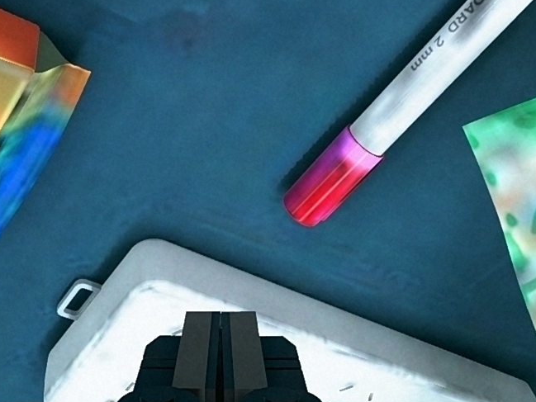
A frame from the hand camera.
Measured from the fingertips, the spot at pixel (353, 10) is 0.144 m away.
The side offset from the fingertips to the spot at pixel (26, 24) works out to 0.060 m to the left.
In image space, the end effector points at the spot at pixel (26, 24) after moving up.
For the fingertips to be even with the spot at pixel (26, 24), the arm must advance 0.104 m.
